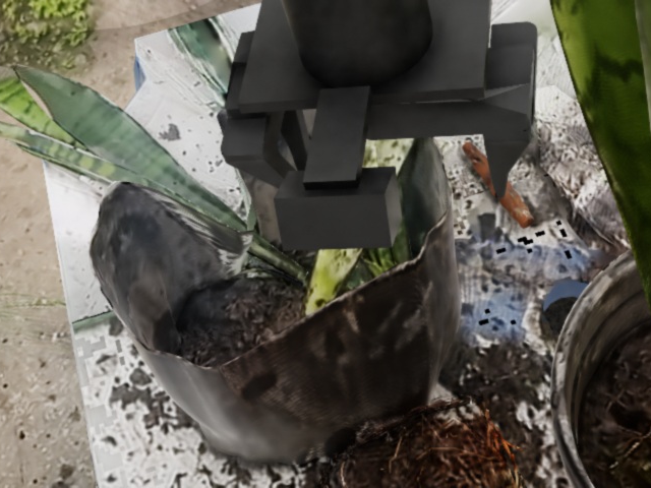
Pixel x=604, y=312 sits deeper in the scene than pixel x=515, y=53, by 5 inches.
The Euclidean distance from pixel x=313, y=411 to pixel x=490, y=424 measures 5 inches.
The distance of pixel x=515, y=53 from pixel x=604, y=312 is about 8 inches.
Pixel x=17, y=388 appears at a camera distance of 58 inches.
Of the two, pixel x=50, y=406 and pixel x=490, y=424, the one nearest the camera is pixel x=490, y=424.
